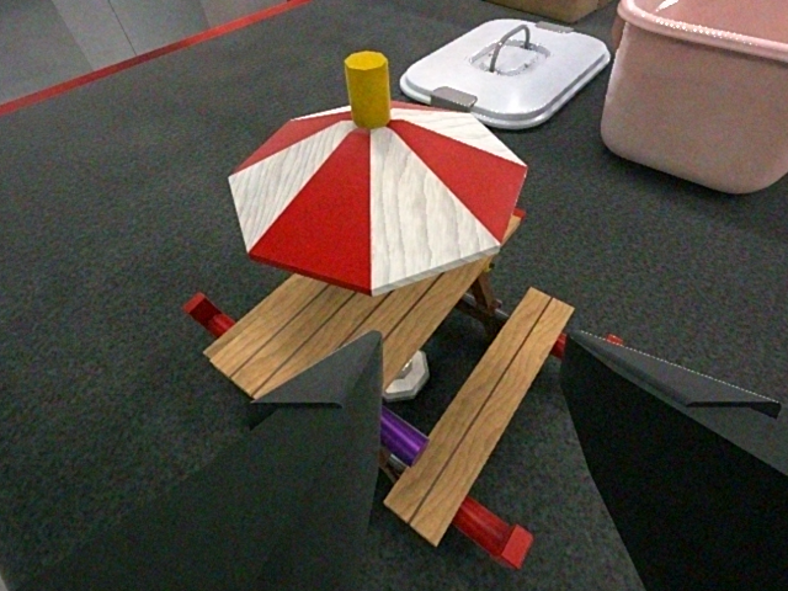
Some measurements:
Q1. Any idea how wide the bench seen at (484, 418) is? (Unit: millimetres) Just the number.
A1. 31

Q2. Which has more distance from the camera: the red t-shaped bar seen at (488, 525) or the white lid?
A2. white lid

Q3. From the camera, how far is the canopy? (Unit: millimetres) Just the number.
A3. 133

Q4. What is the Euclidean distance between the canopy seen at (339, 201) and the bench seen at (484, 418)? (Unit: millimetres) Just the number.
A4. 145

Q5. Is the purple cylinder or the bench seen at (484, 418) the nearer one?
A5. purple cylinder

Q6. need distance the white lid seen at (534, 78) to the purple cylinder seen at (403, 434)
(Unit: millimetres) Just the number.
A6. 540

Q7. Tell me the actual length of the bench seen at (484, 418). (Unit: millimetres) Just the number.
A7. 162

